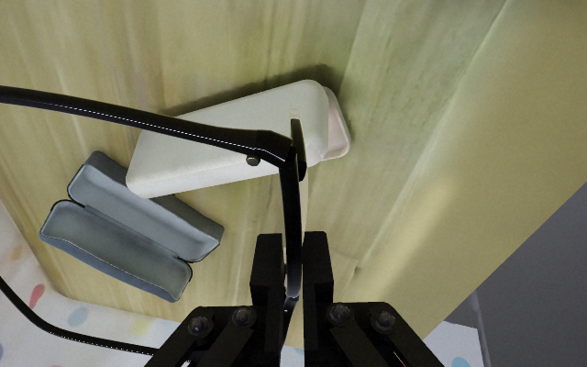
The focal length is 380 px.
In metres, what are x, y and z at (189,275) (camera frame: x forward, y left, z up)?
(0.442, 0.120, -0.107)

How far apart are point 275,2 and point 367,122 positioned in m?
0.116

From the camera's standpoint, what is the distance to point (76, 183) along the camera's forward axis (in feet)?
1.301

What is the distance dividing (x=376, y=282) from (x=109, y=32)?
1.279 ft

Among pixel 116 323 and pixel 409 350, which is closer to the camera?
pixel 409 350

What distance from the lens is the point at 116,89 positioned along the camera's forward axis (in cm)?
32.5

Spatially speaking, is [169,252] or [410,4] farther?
[169,252]

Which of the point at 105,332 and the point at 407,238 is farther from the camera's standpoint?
the point at 105,332

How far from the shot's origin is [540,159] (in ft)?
1.016

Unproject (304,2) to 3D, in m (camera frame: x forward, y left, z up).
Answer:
(0.250, -0.007, 0.119)

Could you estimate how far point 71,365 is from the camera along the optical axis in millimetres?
585

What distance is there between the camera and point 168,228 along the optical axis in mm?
451

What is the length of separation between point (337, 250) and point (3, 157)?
38.2cm

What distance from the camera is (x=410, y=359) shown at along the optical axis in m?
0.081

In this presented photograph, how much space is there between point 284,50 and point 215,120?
2.80 inches

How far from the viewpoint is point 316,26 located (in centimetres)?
26.0

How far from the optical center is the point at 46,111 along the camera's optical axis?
356 millimetres
